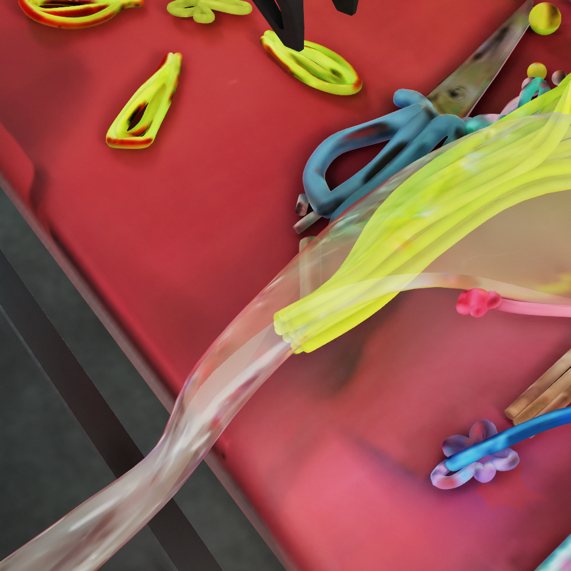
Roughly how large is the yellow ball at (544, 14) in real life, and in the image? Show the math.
Real size ≈ 1.9 cm
Edge pixels: (544, 2), (544, 35)
Apparent size = 35 − 2 = 33 px
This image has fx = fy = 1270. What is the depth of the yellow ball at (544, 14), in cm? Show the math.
Distance from the camera = focal length × real size ÷ apparent size = 1270 × 1.9 ÷ 33 = 73.1 cm
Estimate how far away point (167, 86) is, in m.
0.731
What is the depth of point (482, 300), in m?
0.575
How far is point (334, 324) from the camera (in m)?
0.584
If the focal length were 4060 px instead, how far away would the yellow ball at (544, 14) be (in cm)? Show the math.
Distance from the camera = focal length × real size ÷ apparent size = 4060 × 1.9 ÷ 33 = 233.8 cm
